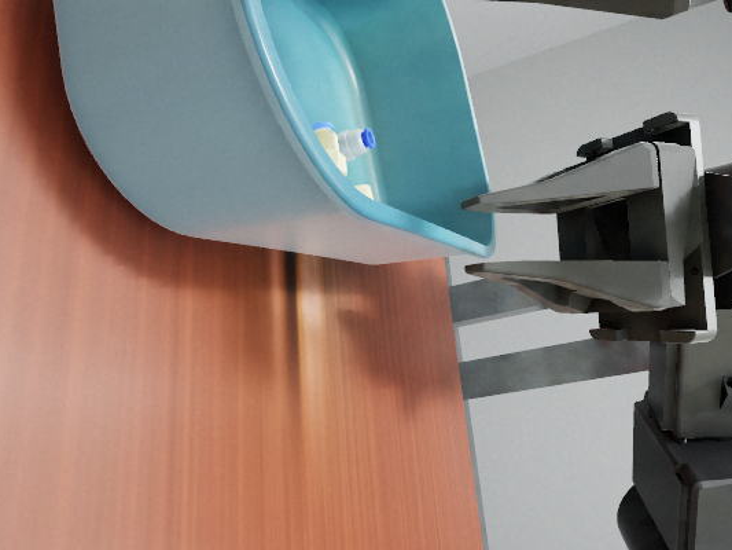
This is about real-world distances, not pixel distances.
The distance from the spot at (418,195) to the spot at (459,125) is 1.8 inches.
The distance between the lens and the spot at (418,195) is 14.0 inches.
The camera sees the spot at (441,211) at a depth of 13.7 inches.
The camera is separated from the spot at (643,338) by 11.5 inches.
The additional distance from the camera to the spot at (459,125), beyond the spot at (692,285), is 3.4 inches.
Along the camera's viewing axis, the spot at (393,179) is 14.2 inches out.
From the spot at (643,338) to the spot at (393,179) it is 6.3 inches.
